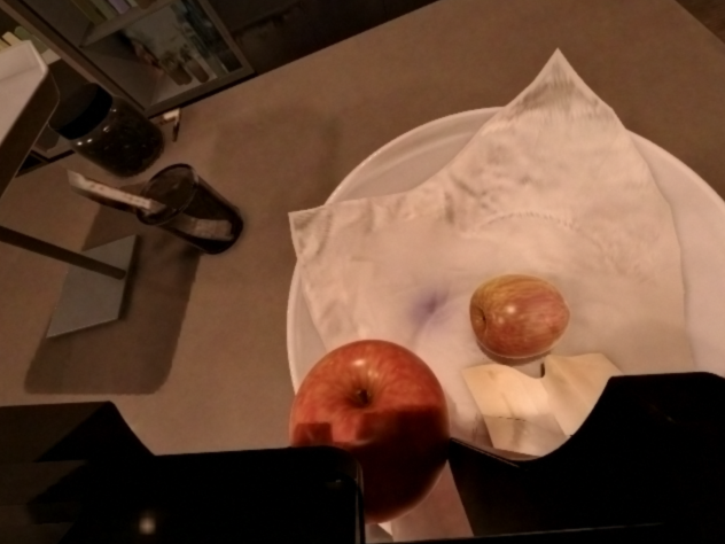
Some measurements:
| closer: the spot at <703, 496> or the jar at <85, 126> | the spot at <703, 496> |
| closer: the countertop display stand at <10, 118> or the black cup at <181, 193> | the countertop display stand |
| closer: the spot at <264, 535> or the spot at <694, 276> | the spot at <264, 535> |
